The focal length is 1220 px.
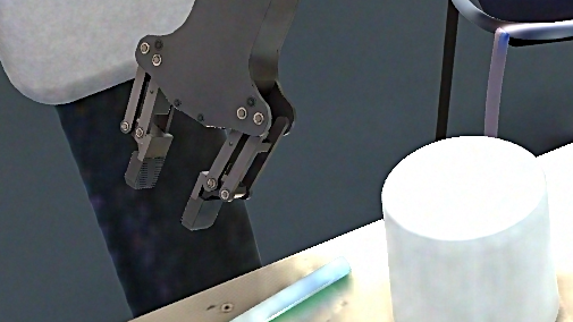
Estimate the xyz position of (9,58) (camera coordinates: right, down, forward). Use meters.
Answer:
(-0.200, -0.074, 0.870)

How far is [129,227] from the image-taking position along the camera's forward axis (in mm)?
1007

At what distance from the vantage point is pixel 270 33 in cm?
59.2

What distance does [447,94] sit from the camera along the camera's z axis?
79.13 inches

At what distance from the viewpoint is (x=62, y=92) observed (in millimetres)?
885

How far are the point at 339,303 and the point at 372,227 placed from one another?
74 mm

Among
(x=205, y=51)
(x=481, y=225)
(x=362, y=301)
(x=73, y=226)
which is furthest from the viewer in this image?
(x=73, y=226)

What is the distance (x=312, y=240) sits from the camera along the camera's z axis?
2144 mm

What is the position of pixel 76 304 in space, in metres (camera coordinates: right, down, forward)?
(-0.369, 0.253, 2.126)

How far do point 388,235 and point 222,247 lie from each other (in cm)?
34.3

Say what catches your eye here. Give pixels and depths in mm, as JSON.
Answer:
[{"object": "white cylinder", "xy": [497, 256], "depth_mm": 689}]

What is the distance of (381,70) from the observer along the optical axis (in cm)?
250.5

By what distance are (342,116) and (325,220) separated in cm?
30.4

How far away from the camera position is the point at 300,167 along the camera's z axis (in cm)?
231.1

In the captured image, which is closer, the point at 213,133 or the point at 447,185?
the point at 447,185

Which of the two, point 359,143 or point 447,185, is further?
point 359,143

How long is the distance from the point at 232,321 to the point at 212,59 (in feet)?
0.791

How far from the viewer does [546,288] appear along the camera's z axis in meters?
0.730
